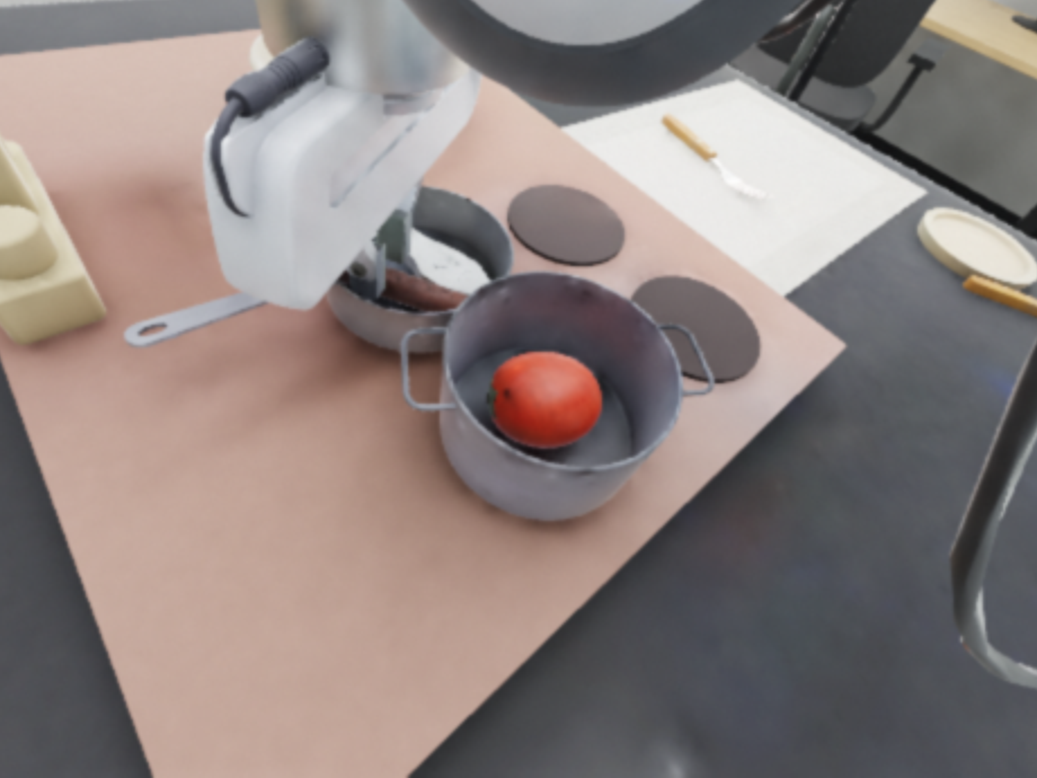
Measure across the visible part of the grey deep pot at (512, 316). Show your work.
True size ≈ 12.9 cm
Opposite edges: (455, 468), (626, 297)
Size in pixels = √((626 - 455)² + (468 - 297)²) = 242 px
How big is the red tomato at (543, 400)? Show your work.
True size ≈ 6.0 cm
Opposite edges: (486, 400), (601, 400)
Size in pixels = 601 - 486 = 115 px
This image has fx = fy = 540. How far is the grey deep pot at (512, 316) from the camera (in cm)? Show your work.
Distance from the camera = focal length · true size / size in pixels = 540 · 12.9 / 242 = 28.8 cm
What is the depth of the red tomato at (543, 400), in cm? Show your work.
Distance from the camera = focal length · true size / size in pixels = 540 · 6.0 / 115 = 28.2 cm
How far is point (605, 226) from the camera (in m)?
0.45
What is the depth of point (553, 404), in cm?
26.4
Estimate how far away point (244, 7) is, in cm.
67.6
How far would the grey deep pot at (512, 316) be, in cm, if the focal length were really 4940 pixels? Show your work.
Distance from the camera = focal length · true size / size in pixels = 4940 · 12.9 / 242 = 263.3 cm
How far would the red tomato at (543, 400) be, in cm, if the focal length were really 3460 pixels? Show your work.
Distance from the camera = focal length · true size / size in pixels = 3460 · 6.0 / 115 = 180.5 cm
